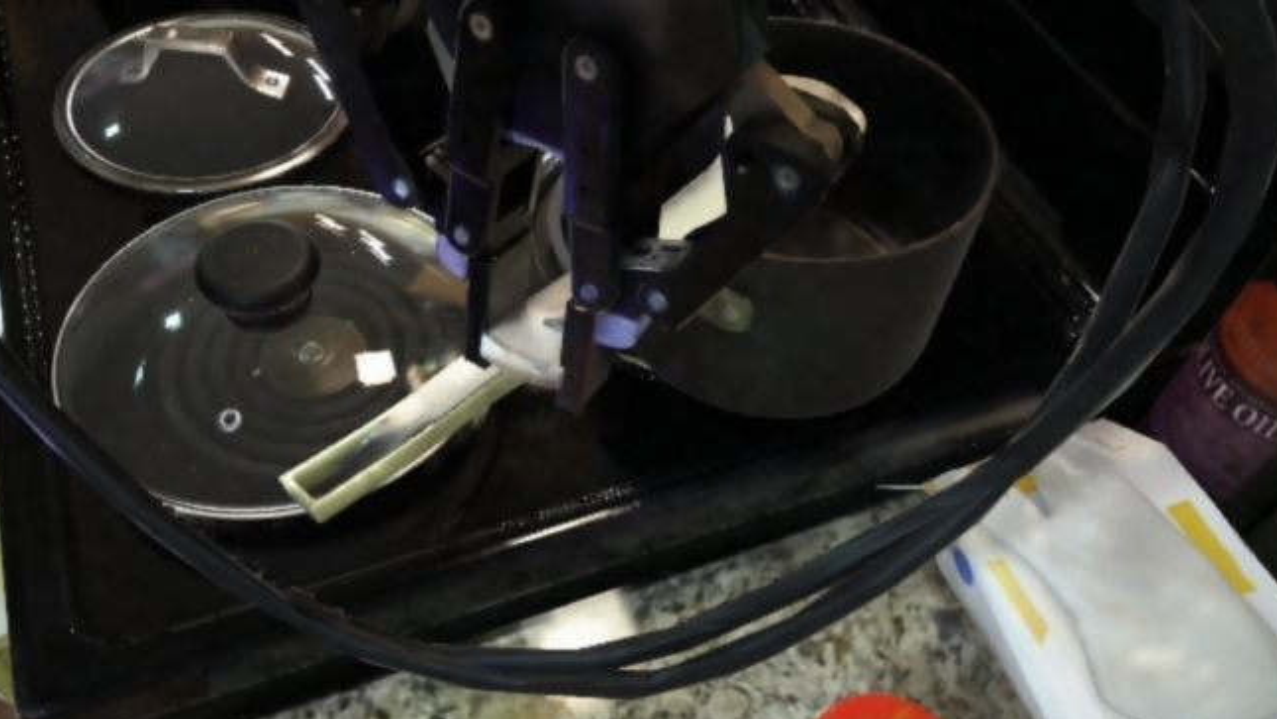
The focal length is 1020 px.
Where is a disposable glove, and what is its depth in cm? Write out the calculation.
Position in the image: (1216, 644)
Edge pixels: (1085, 652), (1199, 549)
Size in pixels = √((1199 - 1085)² + (652 - 549)²) = 154 px
True size ≈ 7.3 cm
Depth = focal length · true size / size in pixels = 1020 · 7.3 / 154 = 48.4 cm
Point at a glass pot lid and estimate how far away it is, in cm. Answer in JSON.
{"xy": [202, 82], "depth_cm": 61.7}
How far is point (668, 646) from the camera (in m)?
0.175
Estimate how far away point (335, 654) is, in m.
0.461
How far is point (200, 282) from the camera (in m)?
0.439
